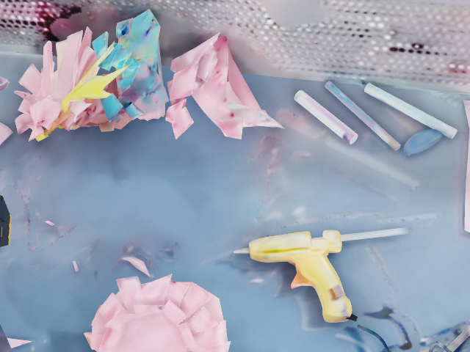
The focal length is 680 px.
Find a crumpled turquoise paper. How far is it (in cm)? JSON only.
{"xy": [136, 48], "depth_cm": 87.1}
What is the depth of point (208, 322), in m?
0.667
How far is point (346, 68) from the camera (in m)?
0.904
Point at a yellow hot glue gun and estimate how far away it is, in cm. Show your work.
Pixel: (316, 261)
Endpoints: (320, 237), (323, 317)
Size in pixels = √((323 − 320)² + (317 − 237)²) = 80 px
True size ≈ 9.1 cm
Depth = focal length × true size ÷ size in pixels = 680 × 9.1 ÷ 80 = 77.3 cm
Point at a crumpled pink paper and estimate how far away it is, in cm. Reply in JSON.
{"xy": [213, 81], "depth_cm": 86.8}
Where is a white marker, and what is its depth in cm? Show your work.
Pixel: (338, 127)
Endpoints: (295, 93), (355, 140)
Size in pixels = √((355 − 295)² + (140 − 93)²) = 76 px
True size ≈ 10.4 cm
Depth = focal length × true size ÷ size in pixels = 680 × 10.4 ÷ 76 = 93.1 cm
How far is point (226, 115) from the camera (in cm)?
85.7
